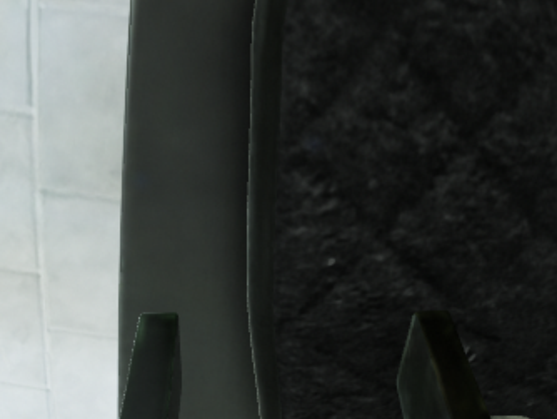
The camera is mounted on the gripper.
Operator: Find the distance between point (556, 291) and the camera. (in inches) A rough figure will do. Number only.
Robot: 6
Operator: How far is point (75, 186) away from point (556, 291), in inches? A rough figure will do. Number only.
Robot: 36
Operator: From the camera, how far is point (552, 106), in inches? A rough figure will do. Number only.
Robot: 5
